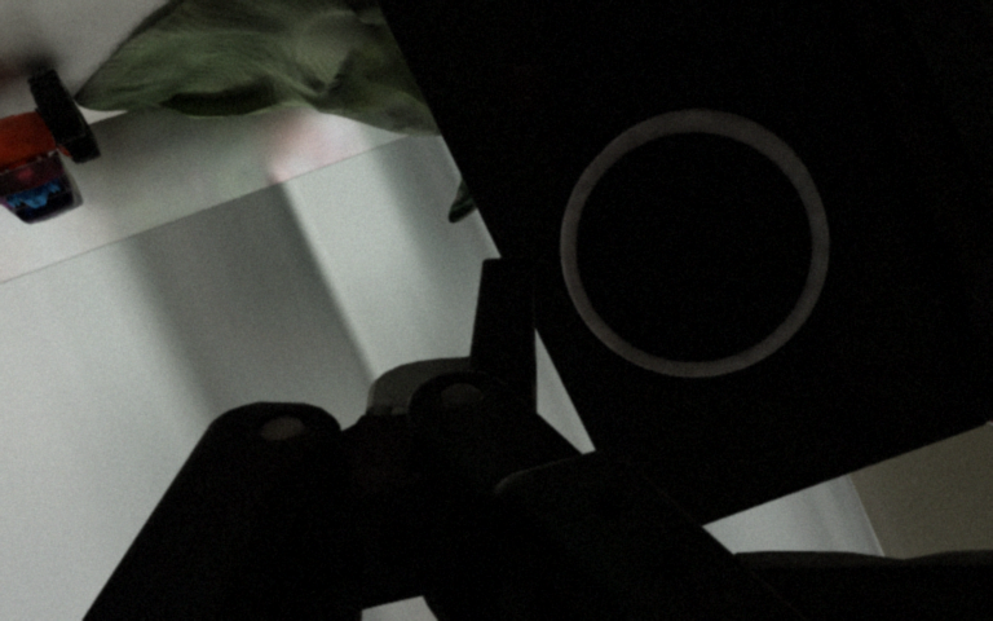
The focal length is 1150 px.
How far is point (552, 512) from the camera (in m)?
0.095
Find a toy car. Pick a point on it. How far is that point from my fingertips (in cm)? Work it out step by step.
Where the fingertips would meet: pixel (744, 298), depth ≈ 17.1 cm
Toy car: pixel (31, 164), depth ≈ 41.1 cm
Ahead = object depth - fingertip depth = 41.1 - 17.1 = 24.0 cm
Right of the fingertips ≈ -20.3 cm
Down from the fingertips ≈ -5.0 cm
Straight-line distance = √(ahead² + right² + down²) = √(24.0² + (-20.3)² + (-5.0)²) = 31.8 cm
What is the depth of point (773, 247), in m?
0.178
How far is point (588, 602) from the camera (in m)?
0.089
